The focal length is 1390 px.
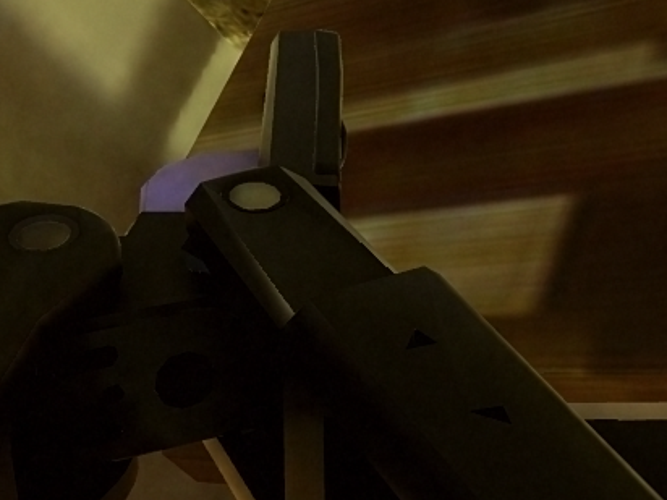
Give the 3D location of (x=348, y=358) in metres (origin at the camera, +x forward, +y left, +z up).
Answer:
(0.093, -0.001, -0.007)

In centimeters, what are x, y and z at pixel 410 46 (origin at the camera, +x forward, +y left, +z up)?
(57.0, -3.1, 8.3)

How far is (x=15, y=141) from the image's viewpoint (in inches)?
25.11

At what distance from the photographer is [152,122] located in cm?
69.6

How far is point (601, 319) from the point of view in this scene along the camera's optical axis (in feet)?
1.34

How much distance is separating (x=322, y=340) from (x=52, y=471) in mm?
36

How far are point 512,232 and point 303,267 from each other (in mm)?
355

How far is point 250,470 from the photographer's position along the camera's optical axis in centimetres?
12.2

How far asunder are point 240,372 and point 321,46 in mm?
46

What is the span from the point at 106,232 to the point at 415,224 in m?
0.38

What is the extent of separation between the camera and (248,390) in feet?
0.40

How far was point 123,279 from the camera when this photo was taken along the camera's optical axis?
0.12 meters

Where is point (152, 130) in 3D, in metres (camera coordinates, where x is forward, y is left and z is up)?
(0.696, 0.090, 0.060)

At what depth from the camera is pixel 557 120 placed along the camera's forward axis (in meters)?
0.48

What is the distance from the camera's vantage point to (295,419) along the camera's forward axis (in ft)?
0.34

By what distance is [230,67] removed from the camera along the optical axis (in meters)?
0.74
